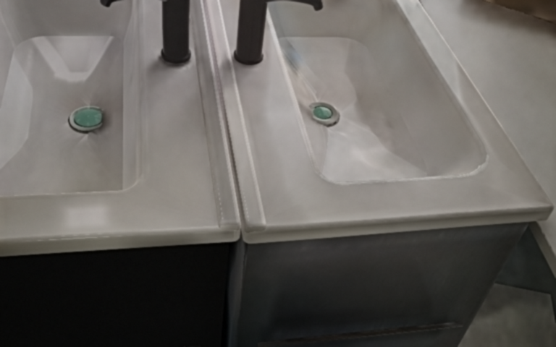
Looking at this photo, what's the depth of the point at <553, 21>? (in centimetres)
Around 114.7cm

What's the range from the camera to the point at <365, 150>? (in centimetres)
Around 101.5cm

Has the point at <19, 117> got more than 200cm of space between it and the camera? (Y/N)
N

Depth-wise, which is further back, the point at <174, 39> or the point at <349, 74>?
The point at <349, 74>

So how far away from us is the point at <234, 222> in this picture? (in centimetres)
Around 70.8cm

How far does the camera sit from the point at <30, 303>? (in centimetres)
Around 77.1cm

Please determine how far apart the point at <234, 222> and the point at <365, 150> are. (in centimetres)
Around 37.6cm

